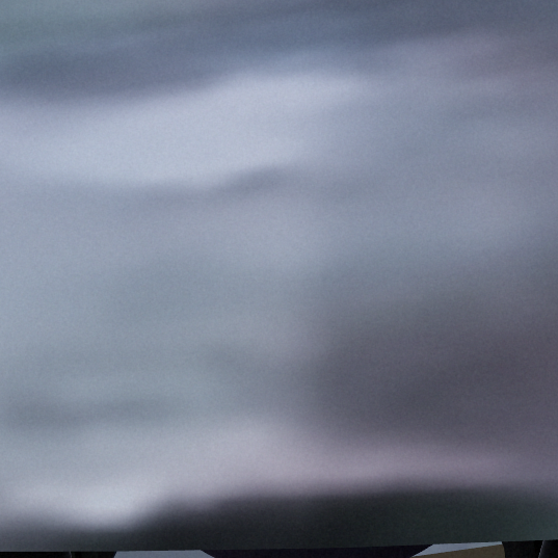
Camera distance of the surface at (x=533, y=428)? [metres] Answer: About 0.095 metres.
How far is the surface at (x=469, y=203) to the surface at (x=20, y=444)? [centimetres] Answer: About 5.4 centimetres.
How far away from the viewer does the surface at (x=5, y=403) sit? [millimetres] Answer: About 100 millimetres.
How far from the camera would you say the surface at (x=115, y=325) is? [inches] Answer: About 3.9 inches.
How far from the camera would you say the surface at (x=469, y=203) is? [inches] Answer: About 3.6 inches.
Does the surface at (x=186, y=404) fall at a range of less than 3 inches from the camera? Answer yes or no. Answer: No.
